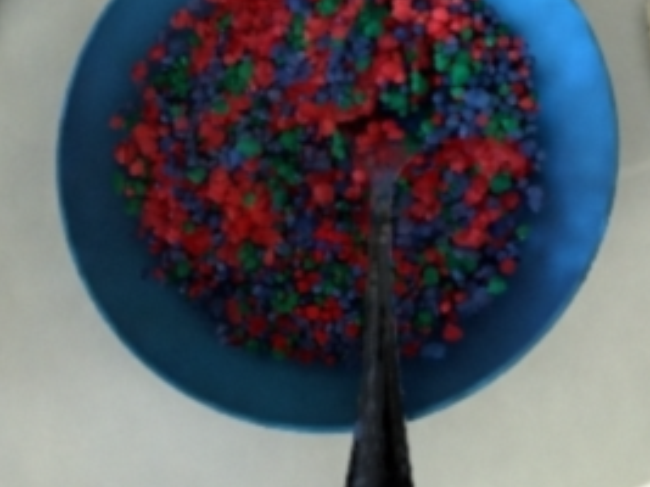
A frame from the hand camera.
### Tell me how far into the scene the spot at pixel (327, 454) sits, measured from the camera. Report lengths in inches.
8.6in

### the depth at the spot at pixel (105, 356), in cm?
23.5cm

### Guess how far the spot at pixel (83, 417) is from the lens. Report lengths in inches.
9.3in

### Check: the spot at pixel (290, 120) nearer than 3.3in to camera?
no

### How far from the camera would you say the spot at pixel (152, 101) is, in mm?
201mm

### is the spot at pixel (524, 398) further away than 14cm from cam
yes

